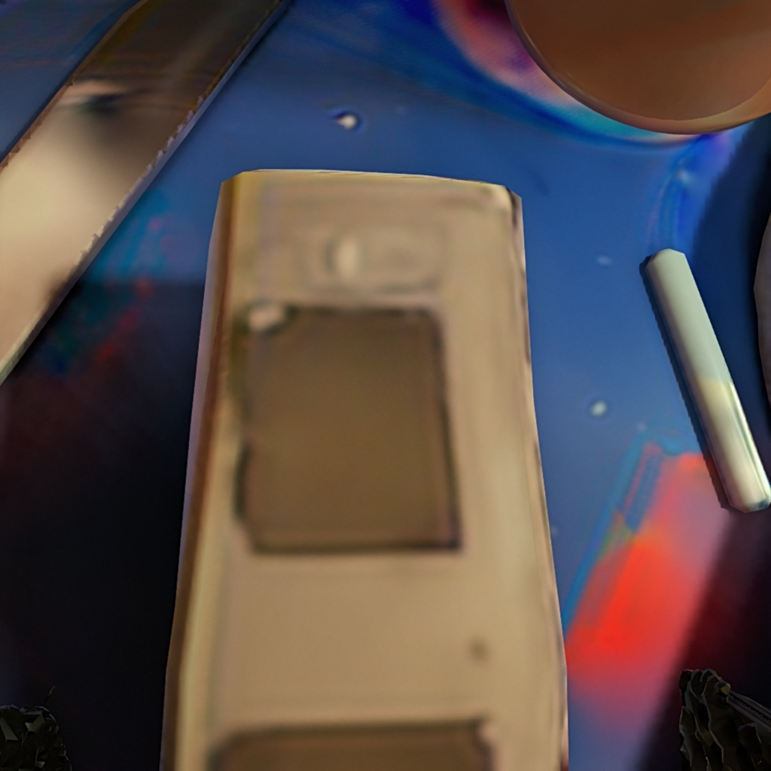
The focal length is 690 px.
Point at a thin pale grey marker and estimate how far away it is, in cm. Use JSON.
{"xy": [743, 476], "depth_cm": 15.4}
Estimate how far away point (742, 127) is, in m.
0.183
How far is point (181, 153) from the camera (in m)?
0.165
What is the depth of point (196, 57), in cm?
16.0
